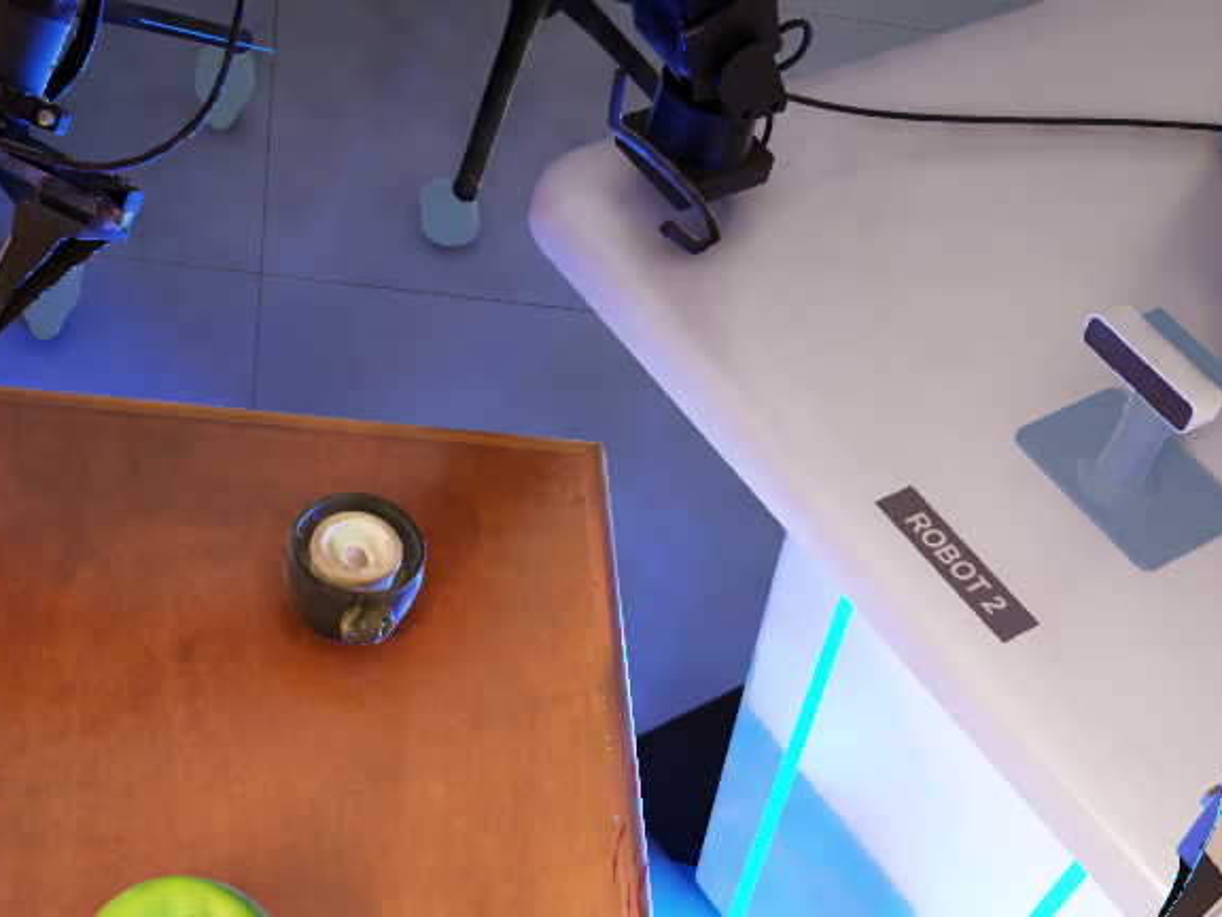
**How broad is the black bottle cap at (x=332, y=589)?**
Something like 0.06 m.

**For this image, determine the depth of the chair at (x=442, y=215).**
Estimated at 2.26 m.

**Distance of the black bottle cap at (x=332, y=589) from the lens?**
It's roughly 0.94 m from the lens.

